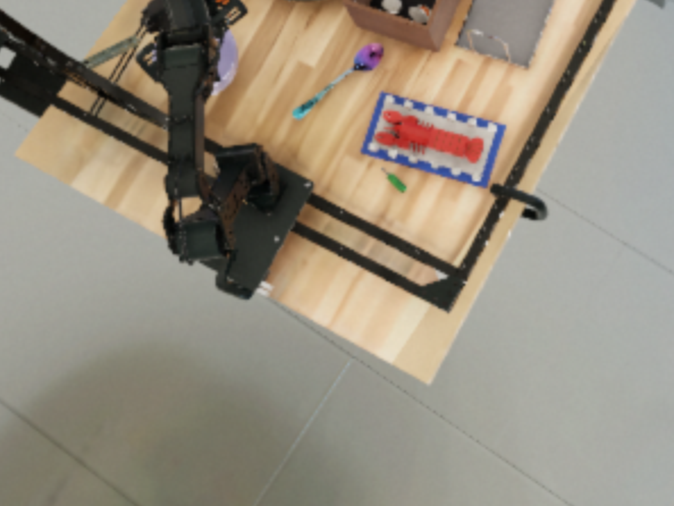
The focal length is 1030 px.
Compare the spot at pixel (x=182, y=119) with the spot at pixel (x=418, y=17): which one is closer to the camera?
spot at pixel (x=182, y=119)
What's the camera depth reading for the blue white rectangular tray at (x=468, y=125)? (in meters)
1.76
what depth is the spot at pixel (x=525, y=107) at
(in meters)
1.75
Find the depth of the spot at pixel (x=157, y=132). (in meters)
1.92
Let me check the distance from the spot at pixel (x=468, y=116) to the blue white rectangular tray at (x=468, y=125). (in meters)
0.02
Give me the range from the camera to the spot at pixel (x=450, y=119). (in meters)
1.76
